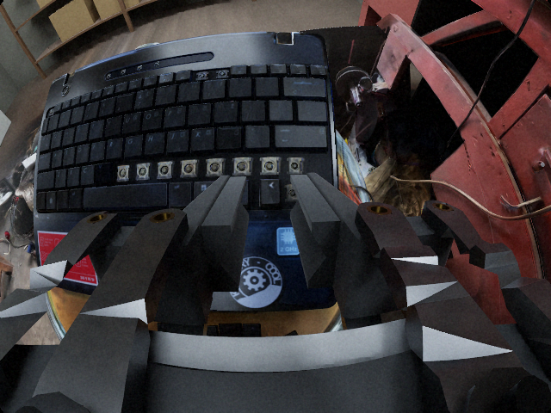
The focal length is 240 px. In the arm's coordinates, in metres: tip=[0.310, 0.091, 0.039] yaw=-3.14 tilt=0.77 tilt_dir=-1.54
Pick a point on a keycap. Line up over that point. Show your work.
Keycap: pixel (267, 187)
Going straight down, the gripper lands at: (271, 227)
Offset right in the image ≈ -0.002 m
Offset up in the image ≈ 0.023 m
Image right, in the arm's axes = (cos(yaw), sin(yaw)) = (cos(-3.14), sin(-3.14)) = (-1.000, -0.002)
Image up, in the arm's axes = (-sin(yaw), cos(yaw)) = (0.002, -1.000)
Move = offset right × image right + offset up × image up = -0.002 × (-1.000, -0.002) + 0.023 × (0.002, -1.000) = (0.002, -0.023) m
Goal = tip + move = (0.310, 0.091) + (0.002, -0.023) = (0.312, 0.068) m
Distance to move = √(0.002² + (-0.023)²) = 0.023 m
Lined up to begin with (within 0.02 m)? 0.023 ≥ 0.02, so no
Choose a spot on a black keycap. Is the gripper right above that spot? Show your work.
Black keycap: pixel (104, 170)
Going straight down, the gripper lands at: (271, 227)
Offset right in the image ≈ -0.124 m
Offset up in the image ≈ 0.039 m
Image right, in the arm's axes = (cos(yaw), sin(yaw)) = (cos(-3.14), sin(-3.14)) = (-1.000, -0.002)
Image up, in the arm's axes = (-sin(yaw), cos(yaw)) = (0.002, -1.000)
Move = offset right × image right + offset up × image up = -0.124 × (-1.000, -0.002) + 0.039 × (0.002, -1.000) = (0.124, -0.039) m
Goal = tip + move = (0.310, 0.091) + (0.124, -0.039) = (0.434, 0.052) m
Distance to move = √(0.124² + (-0.039)²) = 0.130 m
Lined up (within 0.02 m)? 0.130 ≥ 0.02, so no
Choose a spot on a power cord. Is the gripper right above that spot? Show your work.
Power cord: pixel (454, 188)
Going straight down, the gripper lands at: (271, 227)
Offset right in the image ≈ 0.293 m
Offset up in the image ≈ 0.089 m
Image right, in the arm's axes = (cos(yaw), sin(yaw)) = (cos(-3.14), sin(-3.14)) = (-1.000, -0.002)
Image up, in the arm's axes = (-sin(yaw), cos(yaw)) = (0.002, -1.000)
Move = offset right × image right + offset up × image up = 0.293 × (-1.000, -0.002) + 0.089 × (0.002, -1.000) = (-0.293, -0.090) m
Goal = tip + move = (0.310, 0.091) + (-0.293, -0.090) = (0.017, 0.001) m
Distance to move = √((-0.293)² + (-0.090)²) = 0.307 m
Lined up (within 0.02 m)? 0.307 ≥ 0.02, so no
